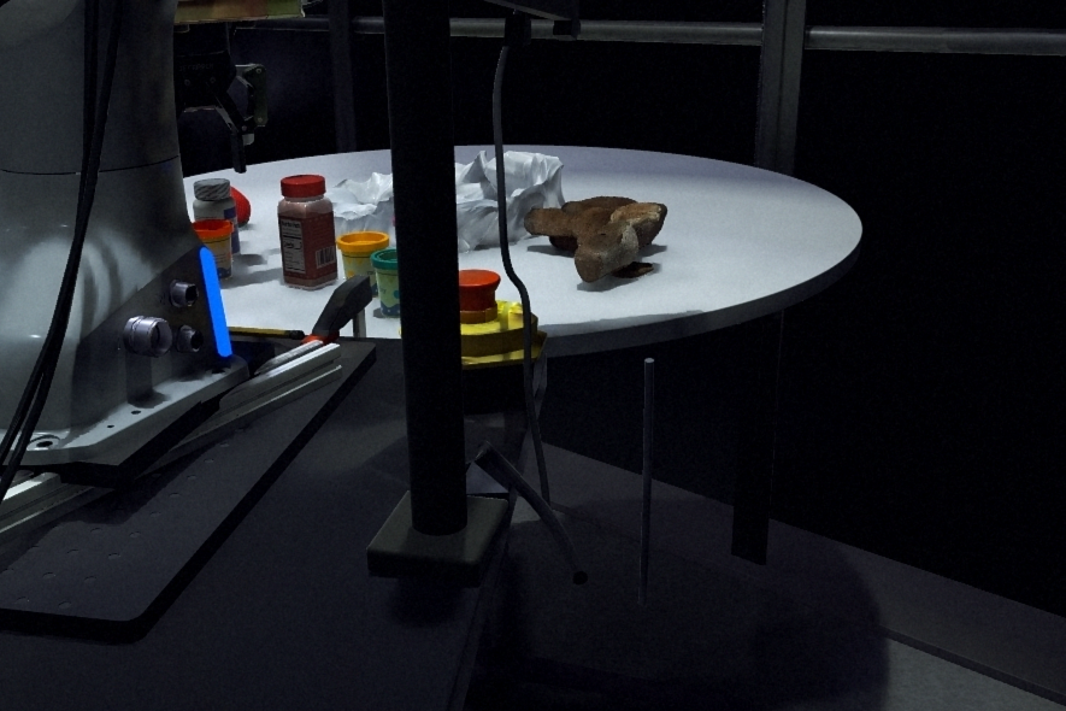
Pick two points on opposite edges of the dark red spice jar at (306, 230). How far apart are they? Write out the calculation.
Physical span ≈ 9.0 cm
Endpoints: (304, 197), (311, 288)
Span in pixels = sqrt((311 - 304)^2 + (288 - 197)^2) = 91 px
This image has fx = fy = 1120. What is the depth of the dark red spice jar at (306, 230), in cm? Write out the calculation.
Distance = focal length * physical span / span in pixels = 1120 * 9.0 / 91 = 110.8 cm
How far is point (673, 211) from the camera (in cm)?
137.5
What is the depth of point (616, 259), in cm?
107.5
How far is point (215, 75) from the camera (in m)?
1.081
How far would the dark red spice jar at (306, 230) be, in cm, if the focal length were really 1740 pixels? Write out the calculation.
Distance = focal length * physical span / span in pixels = 1740 * 9.0 / 91 = 172.1 cm
